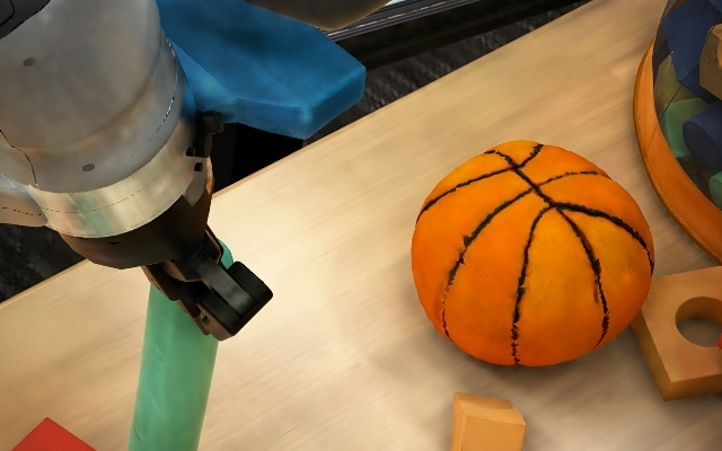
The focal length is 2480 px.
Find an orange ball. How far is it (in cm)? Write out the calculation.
Pixel: (481, 244)
Edges: (424, 307), (636, 202)
Span in the image = √((636 − 424)² + (307 − 202)²) = 237 px
Real span ≈ 13.8 cm
Distance from the camera = focal length × real span ÷ span in the image = 2480 × 13.8 ÷ 237 = 144.4 cm
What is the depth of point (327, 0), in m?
0.949
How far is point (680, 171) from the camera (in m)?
1.544
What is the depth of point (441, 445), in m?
1.444
